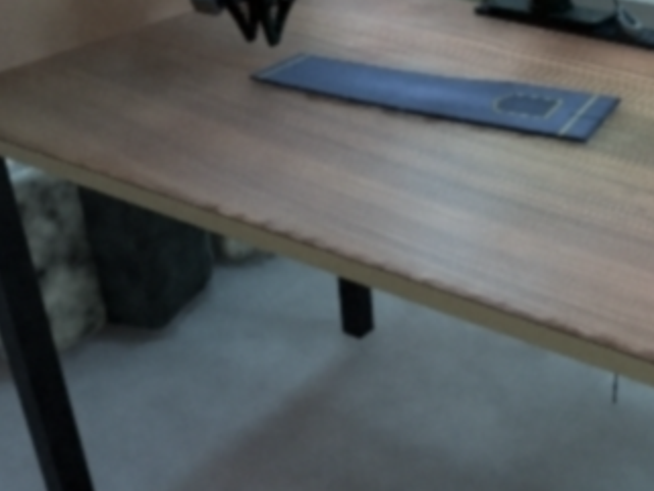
what is distance of the denim trousers at pixel (x=396, y=94) to the camera
In m, please. A rough figure will do.
1.3 m
Which is nearer to us in this shot, the point at (x=614, y=467) or the point at (x=247, y=314)?
The point at (x=614, y=467)
Tell me how far into the scene the point at (x=434, y=424) sits, measured from the camera. In m, please. A rough figure will do.
1.9 m
Let me know the depth of the point at (x=331, y=371). In m, please. A rough figure will do.
2.0 m
Depth check: which is nearer the camera, the point at (x=331, y=104) or the point at (x=247, y=475)?
The point at (x=331, y=104)
What's the depth to the point at (x=29, y=159)? In m, please. A rough figure will do.
1.2 m
